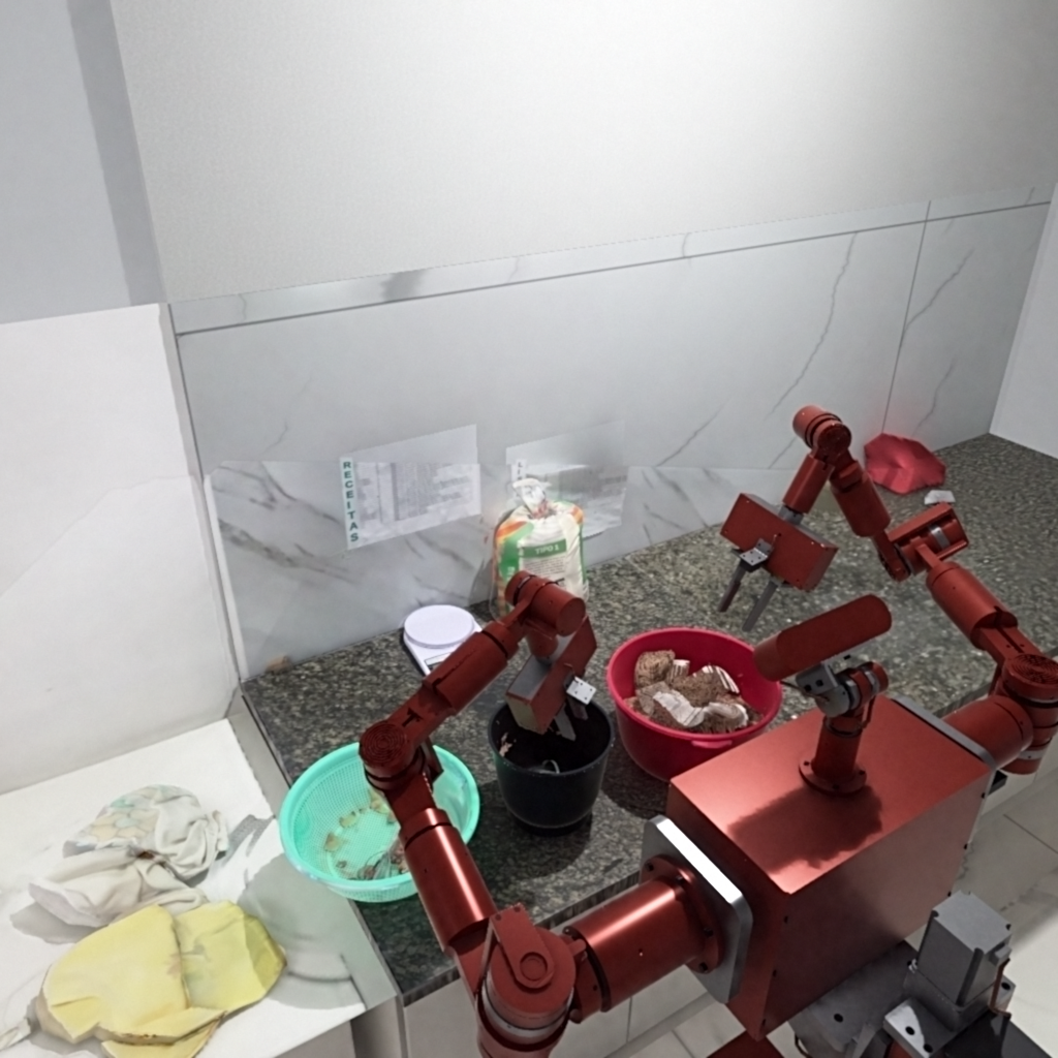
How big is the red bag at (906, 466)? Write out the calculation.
Real size ≈ 22.0 cm
Edges: (865, 457), (945, 475)
Size in pixels = √((945 − 865)² + (475 − 457)²) = 82 px
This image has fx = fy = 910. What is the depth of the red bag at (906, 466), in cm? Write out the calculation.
Distance from the camera = focal length × real size / size in pixels = 910 × 22.0 / 82 = 244.1 cm
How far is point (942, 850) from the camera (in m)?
0.985
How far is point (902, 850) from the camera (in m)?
0.923
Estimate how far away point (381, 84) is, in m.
1.462
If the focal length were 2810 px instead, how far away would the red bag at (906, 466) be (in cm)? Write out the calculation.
Distance from the camera = focal length × real size / size in pixels = 2810 × 22.0 / 82 = 753.9 cm
